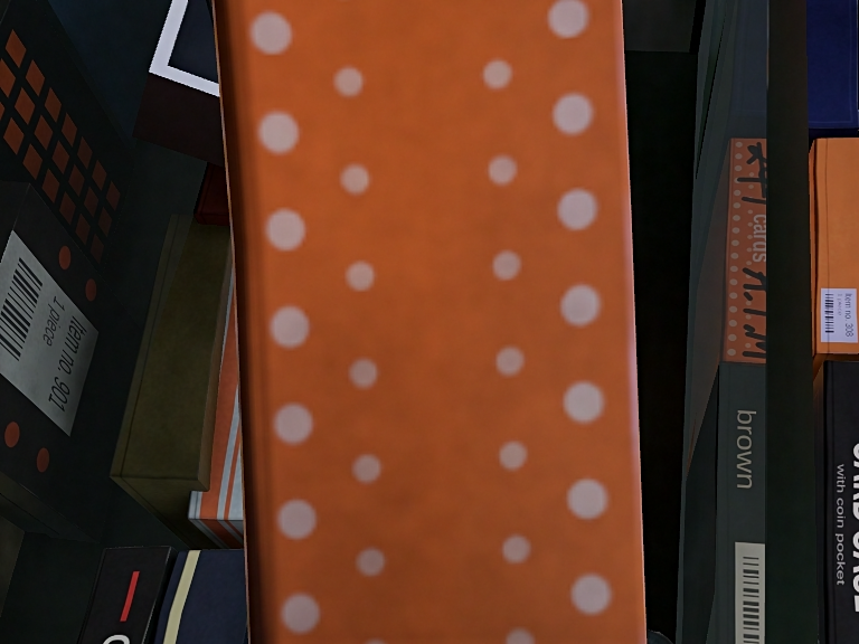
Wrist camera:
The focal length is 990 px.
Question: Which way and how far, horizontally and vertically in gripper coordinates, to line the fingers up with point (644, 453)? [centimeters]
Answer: right 10.7 and down 19.0

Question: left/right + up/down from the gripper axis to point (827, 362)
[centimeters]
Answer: right 13.5 and down 8.2

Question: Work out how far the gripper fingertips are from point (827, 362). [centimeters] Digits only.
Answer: 27.1

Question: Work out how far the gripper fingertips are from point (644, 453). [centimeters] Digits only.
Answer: 39.6

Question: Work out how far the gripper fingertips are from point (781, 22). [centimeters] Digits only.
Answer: 18.0

